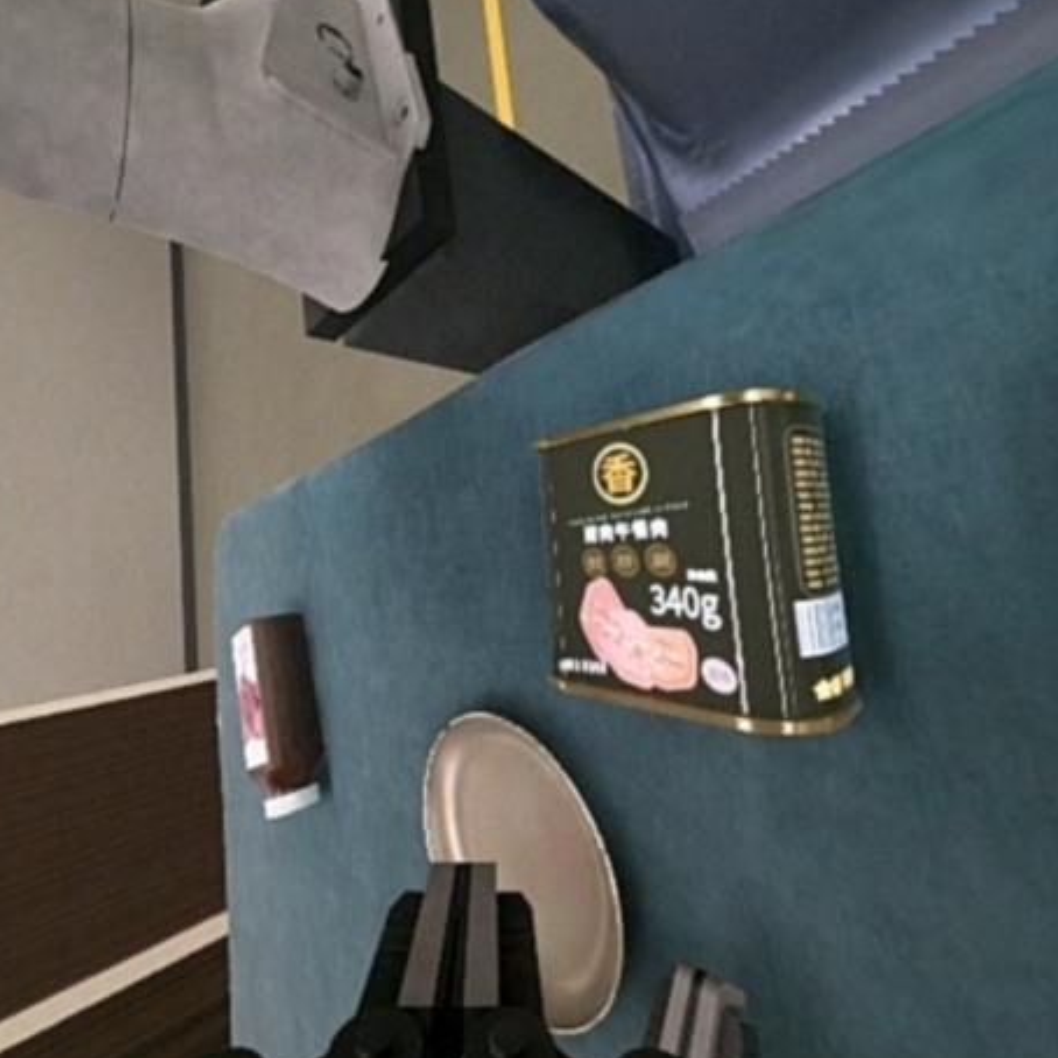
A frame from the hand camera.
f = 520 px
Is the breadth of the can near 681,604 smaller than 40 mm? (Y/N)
N.
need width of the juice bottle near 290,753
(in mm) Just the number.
62
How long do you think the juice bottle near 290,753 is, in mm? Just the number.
142
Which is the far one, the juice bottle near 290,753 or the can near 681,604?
juice bottle
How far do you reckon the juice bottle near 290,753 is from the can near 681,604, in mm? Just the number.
390
